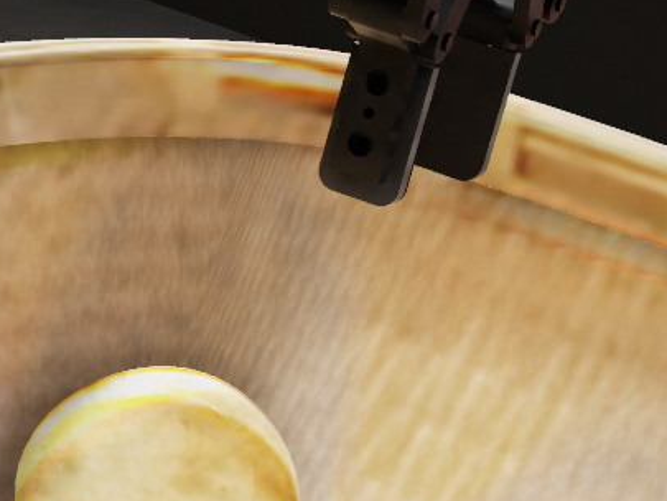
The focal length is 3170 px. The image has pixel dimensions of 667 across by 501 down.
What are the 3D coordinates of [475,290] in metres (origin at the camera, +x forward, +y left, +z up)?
(1.113, -0.050, -0.014)

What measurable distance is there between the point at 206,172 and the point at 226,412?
9.5 centimetres

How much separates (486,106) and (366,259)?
272mm

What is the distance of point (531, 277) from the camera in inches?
43.64

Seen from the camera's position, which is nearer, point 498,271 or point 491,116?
point 491,116

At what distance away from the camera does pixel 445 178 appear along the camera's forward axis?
3.679ft

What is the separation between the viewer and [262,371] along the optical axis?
1.12m

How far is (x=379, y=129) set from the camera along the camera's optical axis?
30.90 inches

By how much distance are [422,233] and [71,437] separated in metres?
0.15

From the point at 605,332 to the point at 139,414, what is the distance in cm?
16.4

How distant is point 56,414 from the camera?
1079 millimetres

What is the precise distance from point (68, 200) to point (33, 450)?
0.301 feet

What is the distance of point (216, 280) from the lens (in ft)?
3.69

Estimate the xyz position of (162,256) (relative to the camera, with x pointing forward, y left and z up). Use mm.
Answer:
(1121, 61, -2)

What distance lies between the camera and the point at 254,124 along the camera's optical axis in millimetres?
1124

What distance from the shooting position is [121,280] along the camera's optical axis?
1.12 meters

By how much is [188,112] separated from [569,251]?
14.2 cm

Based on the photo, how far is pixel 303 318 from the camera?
1122 mm

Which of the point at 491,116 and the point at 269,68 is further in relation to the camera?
the point at 269,68

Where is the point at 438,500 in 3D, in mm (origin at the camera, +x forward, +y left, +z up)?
(1098, -37, -86)
